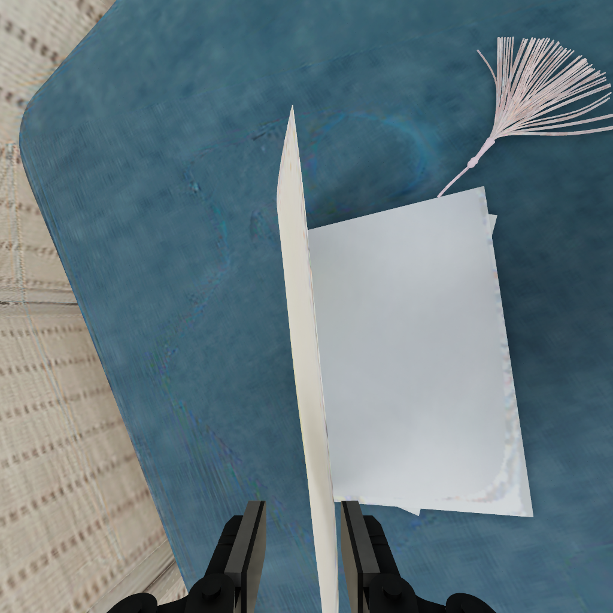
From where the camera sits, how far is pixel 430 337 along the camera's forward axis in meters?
0.212

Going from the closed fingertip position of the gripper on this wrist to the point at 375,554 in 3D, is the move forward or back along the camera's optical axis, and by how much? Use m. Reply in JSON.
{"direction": "back", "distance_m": 0.019}

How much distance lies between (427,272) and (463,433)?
111 mm

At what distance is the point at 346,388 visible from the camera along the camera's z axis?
0.755 ft

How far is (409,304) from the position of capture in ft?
0.711

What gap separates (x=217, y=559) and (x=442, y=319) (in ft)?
0.590

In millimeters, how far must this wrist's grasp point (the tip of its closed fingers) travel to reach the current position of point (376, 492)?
123

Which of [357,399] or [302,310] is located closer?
[302,310]

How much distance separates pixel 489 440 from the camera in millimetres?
199

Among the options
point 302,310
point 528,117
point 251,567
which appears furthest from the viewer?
point 528,117

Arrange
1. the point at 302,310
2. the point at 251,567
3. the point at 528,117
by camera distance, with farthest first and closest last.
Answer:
the point at 528,117, the point at 302,310, the point at 251,567

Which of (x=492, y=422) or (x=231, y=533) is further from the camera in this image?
(x=492, y=422)

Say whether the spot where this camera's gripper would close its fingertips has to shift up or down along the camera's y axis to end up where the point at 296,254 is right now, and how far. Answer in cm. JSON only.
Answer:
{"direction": "up", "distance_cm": 11.0}

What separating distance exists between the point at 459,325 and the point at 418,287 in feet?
0.120

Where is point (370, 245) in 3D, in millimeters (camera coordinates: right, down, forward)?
(48, -45, 227)

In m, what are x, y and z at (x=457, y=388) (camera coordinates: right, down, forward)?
(0.101, 0.055, 0.205)

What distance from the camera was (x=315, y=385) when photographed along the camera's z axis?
4.46 inches

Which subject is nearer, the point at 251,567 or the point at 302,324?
the point at 251,567

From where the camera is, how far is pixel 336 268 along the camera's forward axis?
235 mm

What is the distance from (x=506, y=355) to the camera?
0.645ft

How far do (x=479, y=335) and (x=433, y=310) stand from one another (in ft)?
0.106

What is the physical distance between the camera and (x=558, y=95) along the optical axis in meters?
0.192

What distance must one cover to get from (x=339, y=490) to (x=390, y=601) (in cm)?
16.4

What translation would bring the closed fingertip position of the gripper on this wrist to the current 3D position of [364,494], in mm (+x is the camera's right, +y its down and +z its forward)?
(43, 49, 105)

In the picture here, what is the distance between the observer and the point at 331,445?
0.233 meters

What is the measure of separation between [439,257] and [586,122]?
11.4cm

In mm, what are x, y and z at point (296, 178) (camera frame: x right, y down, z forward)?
(-4, -46, 111)
